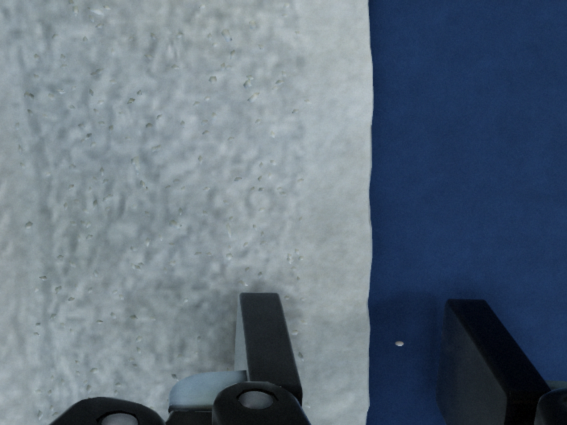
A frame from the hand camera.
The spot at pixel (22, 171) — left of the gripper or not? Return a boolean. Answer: True
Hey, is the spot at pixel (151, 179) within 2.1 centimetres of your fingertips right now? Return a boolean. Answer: False
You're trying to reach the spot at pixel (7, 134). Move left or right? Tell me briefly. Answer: My answer: left.
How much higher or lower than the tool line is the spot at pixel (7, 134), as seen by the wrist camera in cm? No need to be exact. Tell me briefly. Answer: About 4 centimetres up.
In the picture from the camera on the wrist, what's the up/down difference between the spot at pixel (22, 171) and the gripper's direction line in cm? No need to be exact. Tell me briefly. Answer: Around 3 centimetres up, I think.
